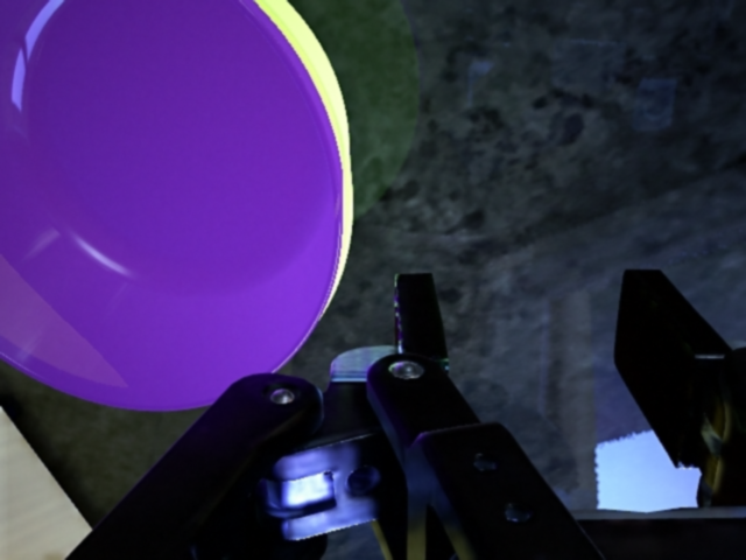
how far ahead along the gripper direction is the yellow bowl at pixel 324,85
2.6cm
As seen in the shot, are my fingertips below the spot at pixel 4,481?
no
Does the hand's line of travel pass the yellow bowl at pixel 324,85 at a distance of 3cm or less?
no
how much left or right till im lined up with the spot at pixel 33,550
left: 14.5cm
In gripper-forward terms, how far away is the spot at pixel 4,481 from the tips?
8.8cm
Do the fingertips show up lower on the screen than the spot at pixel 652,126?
yes
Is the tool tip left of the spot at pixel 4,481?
no
